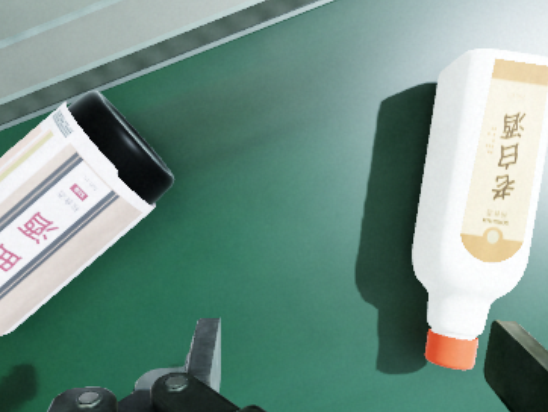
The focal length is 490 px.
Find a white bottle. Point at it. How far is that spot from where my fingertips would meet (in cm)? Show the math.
Where the fingertips would meet: pixel (347, 327), depth ~ 17.3 cm
White bottle: pixel (467, 179), depth ~ 27.0 cm
Forward = object depth - fingertip depth = 27.0 - 17.3 = 9.7 cm
Right of the fingertips ~ 8.2 cm
Down from the fingertips ~ -6.6 cm
Straight-line distance = sqrt(forward**2 + right**2 + down**2) = sqrt(9.7**2 + 8.2**2 + (-6.6)**2) = 14.3 cm
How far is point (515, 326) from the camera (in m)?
0.15
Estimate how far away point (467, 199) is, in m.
0.27
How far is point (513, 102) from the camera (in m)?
0.27
